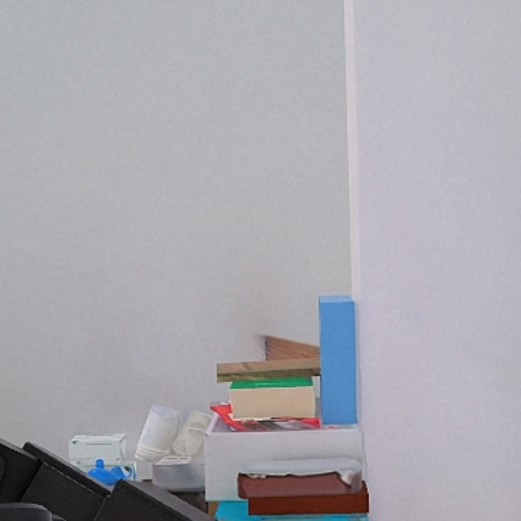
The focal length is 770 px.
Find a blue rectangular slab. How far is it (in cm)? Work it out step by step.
Position in the image: (345, 398)
Opposite edges: (336, 295), (338, 424)
Span in the image = √((338 − 336)² + (424 − 295)²) = 129 px
Physical span ≈ 20.2 cm
Depth = focal length × physical span ÷ span in the image = 770 × 20.2 ÷ 129 = 120.6 cm
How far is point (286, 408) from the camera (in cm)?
116.2
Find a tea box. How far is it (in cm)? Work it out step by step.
Position in the image: (263, 395)
Opposite edges: (231, 401), (314, 396)
Span in the image = √((314 − 231)² + (401 − 396)²) = 83 px
Physical span ≈ 12.6 cm
Depth = focal length × physical span ÷ span in the image = 770 × 12.6 ÷ 83 = 116.9 cm
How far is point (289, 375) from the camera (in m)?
1.23
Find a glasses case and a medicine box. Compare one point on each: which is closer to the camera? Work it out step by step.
Glasses case: pixel (327, 481), depth ≈ 106.4 cm
Medicine box: pixel (89, 447), depth ≈ 129.5 cm
Depths: 106.4 < 129.5
Closer to the camera: glasses case
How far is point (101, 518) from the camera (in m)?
0.80
